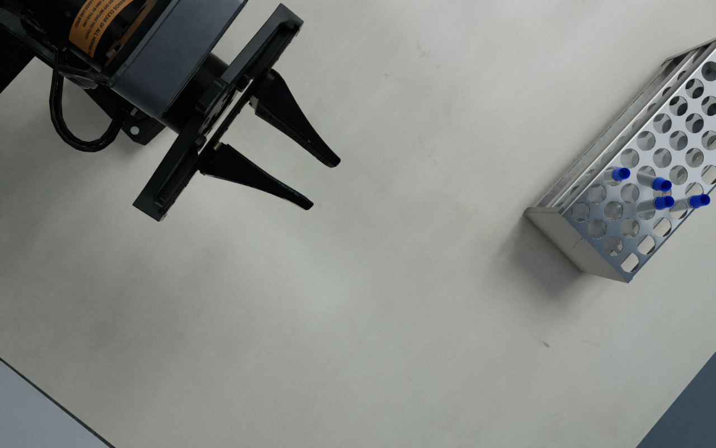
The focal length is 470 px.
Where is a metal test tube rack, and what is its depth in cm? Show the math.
Position in the image: (664, 131)
Opposite edges: (612, 120), (688, 191)
Apparent span = √((688 - 612)² + (191 - 120)²) = 104 px
Physical span ≈ 11.8 cm
Depth = focal length · physical span / apparent span = 470 · 11.8 / 104 = 53.3 cm
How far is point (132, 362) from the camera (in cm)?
54.8
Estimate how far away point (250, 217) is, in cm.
55.5
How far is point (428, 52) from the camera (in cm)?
56.8
